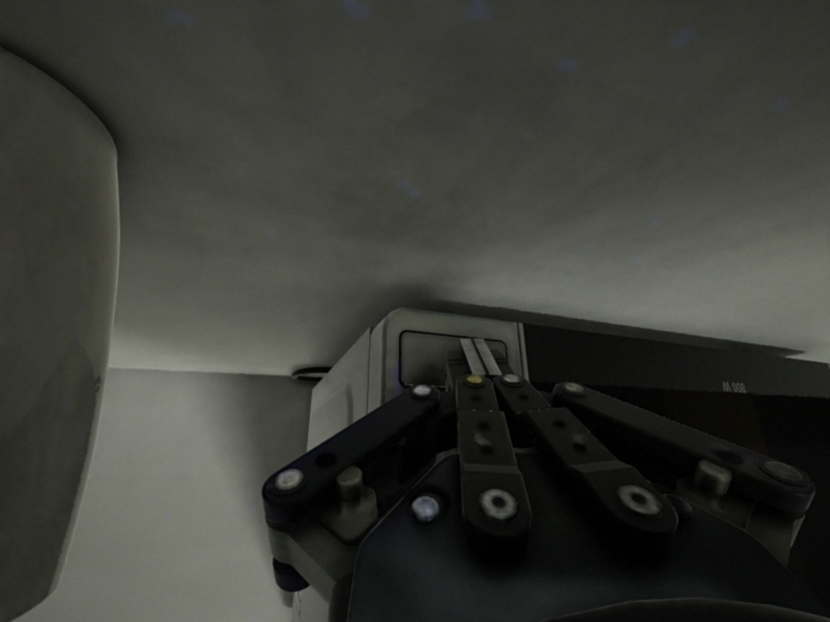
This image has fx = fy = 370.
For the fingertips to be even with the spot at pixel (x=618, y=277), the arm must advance 1 inch.
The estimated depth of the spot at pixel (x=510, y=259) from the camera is 7 inches.
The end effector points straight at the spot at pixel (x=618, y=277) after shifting 3 inches to the right and 1 inch up.
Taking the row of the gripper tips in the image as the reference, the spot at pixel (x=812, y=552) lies below it.
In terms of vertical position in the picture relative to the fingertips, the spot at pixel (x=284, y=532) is further down.
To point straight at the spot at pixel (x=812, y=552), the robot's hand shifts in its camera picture down.
